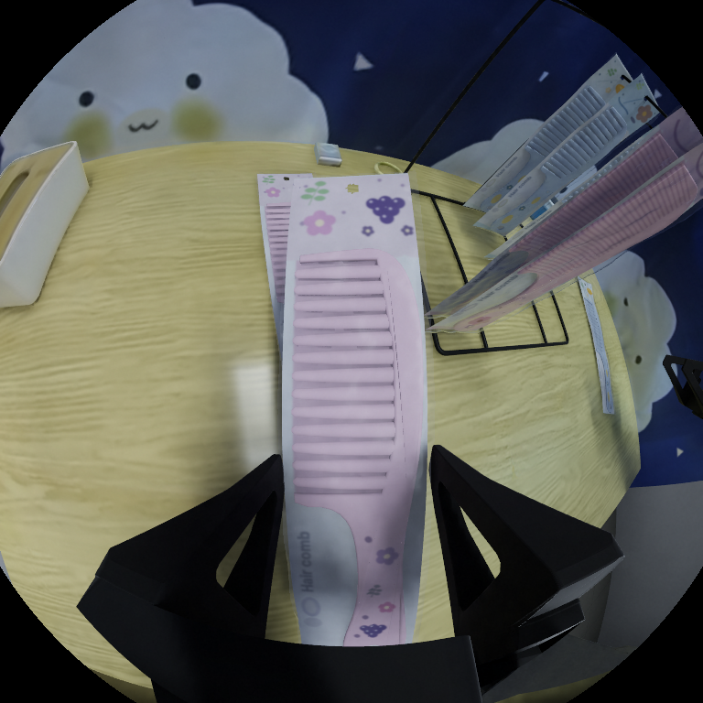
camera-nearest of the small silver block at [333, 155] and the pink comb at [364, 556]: The pink comb
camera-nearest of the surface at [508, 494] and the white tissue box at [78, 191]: The surface at [508, 494]
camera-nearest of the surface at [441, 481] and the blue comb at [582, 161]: The surface at [441, 481]
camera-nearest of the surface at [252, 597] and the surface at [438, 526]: The surface at [252, 597]
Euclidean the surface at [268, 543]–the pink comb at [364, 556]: 0.043m
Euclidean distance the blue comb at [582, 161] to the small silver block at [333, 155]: 0.270m
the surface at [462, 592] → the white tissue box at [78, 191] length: 0.405m
